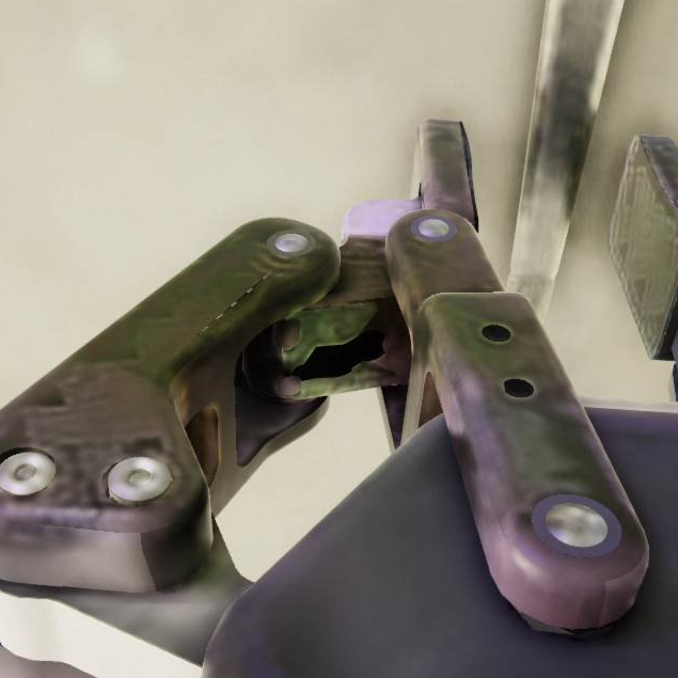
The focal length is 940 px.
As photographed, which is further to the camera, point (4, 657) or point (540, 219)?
point (540, 219)

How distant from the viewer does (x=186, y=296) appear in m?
0.106

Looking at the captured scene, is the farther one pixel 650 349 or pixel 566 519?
pixel 650 349

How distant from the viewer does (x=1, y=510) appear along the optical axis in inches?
3.11

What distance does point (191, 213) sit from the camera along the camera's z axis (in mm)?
180

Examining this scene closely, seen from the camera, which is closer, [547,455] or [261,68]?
[547,455]

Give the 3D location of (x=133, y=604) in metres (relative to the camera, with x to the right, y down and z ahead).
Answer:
(-0.018, 0.023, 0.082)

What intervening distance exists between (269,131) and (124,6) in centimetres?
3.2

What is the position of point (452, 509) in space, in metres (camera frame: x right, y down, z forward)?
(0.010, 0.015, 0.085)

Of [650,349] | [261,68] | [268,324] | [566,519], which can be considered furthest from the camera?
[261,68]

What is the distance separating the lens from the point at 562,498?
3.02 inches

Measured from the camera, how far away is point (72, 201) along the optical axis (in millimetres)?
180

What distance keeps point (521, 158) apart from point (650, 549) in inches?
4.07

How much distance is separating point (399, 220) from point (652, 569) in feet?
0.196

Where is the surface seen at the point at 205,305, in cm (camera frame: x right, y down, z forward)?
(-1.5, -0.4, 10.5)

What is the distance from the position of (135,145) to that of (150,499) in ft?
0.350

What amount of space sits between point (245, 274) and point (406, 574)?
0.046 m

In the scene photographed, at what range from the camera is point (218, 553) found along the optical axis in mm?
88

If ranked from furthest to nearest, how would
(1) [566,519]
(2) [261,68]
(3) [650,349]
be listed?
(2) [261,68] → (3) [650,349] → (1) [566,519]

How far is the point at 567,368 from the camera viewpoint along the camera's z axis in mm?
198

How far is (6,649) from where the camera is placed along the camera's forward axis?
3.53 inches

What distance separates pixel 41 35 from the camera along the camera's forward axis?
16.2 centimetres
